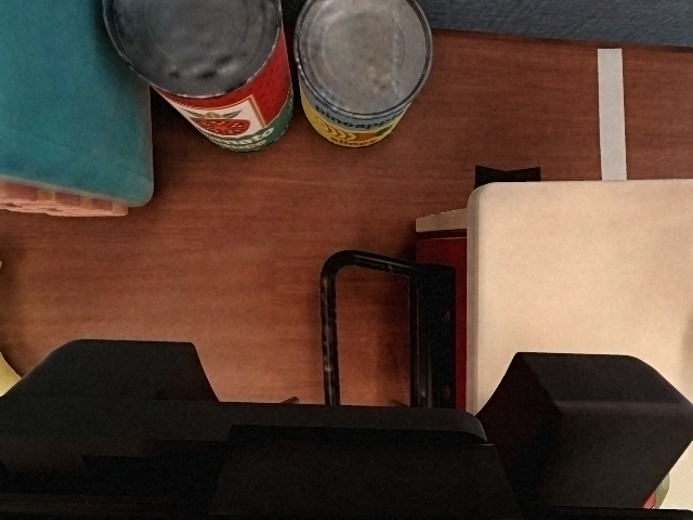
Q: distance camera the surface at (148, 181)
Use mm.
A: The range from the camera to the surface at (148, 181) is 173 mm.
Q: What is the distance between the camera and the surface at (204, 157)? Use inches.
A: The camera sees the surface at (204, 157) at a depth of 8.1 in.
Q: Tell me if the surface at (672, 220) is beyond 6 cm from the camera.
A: Yes
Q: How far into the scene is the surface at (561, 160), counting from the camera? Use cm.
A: From the lens, the surface at (561, 160) is about 22.4 cm away.
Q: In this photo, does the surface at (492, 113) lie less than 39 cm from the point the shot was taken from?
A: Yes
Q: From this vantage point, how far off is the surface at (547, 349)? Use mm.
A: In this image, the depth of the surface at (547, 349) is roughly 122 mm.
